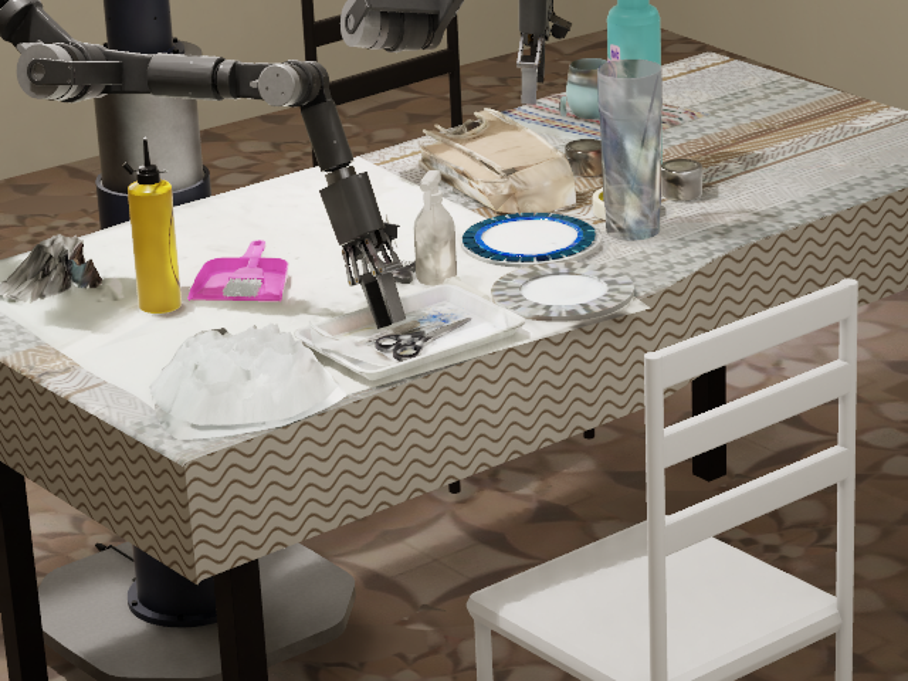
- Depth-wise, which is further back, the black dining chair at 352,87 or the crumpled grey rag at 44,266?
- the black dining chair
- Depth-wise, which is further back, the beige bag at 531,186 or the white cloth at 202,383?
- the beige bag
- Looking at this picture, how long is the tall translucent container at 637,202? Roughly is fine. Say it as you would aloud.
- twenty-six centimetres
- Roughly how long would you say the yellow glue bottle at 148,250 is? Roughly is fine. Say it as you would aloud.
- nineteen centimetres
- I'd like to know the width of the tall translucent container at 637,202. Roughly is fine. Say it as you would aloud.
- nine centimetres
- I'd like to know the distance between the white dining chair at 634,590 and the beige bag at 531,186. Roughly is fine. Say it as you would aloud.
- seventy-three centimetres
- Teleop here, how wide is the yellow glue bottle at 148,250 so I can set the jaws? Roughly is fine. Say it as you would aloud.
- six centimetres
